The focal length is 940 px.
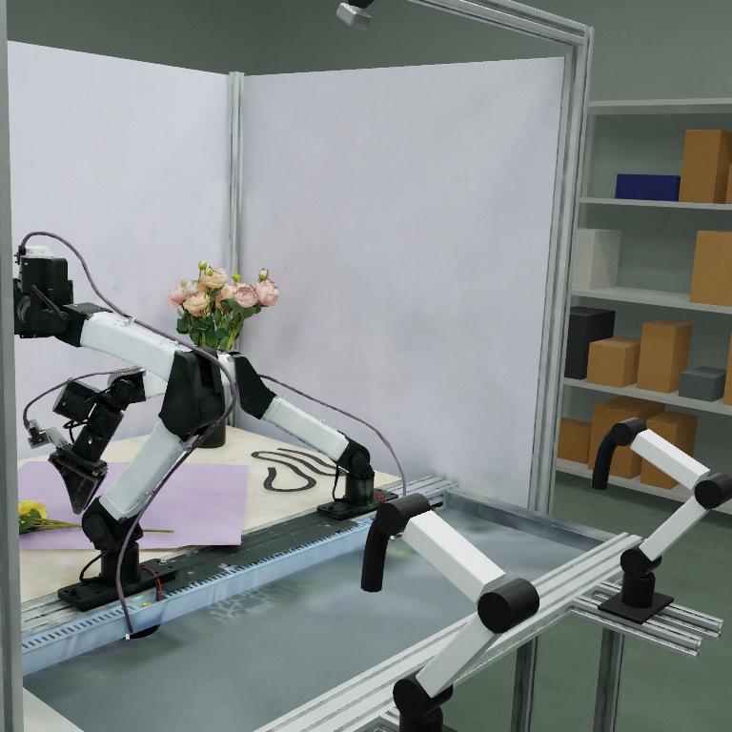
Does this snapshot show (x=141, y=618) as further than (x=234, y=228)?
No

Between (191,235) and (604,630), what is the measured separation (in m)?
1.467

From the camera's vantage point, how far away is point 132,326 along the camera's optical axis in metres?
1.493

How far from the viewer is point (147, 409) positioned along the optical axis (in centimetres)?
254.6

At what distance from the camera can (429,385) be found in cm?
226.8

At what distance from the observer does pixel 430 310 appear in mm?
2240

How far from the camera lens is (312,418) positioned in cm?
194.1

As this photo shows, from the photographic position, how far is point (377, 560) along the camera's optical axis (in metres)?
1.160

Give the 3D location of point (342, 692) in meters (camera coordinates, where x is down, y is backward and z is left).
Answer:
(0.455, -1.305, 0.033)

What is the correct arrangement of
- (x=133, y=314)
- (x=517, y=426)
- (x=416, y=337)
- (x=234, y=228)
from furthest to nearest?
1. (x=234, y=228)
2. (x=133, y=314)
3. (x=416, y=337)
4. (x=517, y=426)

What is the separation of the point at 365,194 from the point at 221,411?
0.999m

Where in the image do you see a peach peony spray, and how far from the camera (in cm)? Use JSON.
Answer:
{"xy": [193, 301], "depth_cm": 236.1}

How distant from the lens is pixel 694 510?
59.11 inches

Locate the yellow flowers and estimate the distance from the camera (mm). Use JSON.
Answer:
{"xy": [37, 519], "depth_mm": 1807}

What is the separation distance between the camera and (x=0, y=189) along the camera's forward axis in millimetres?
1030

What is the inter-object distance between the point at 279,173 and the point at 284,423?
0.881m

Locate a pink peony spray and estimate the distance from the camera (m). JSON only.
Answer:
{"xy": [254, 300], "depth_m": 2.358}

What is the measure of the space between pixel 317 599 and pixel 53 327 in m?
0.656

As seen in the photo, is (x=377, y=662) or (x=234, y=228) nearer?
(x=377, y=662)

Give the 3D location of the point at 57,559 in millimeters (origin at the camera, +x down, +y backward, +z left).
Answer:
(349, -1685, 555)
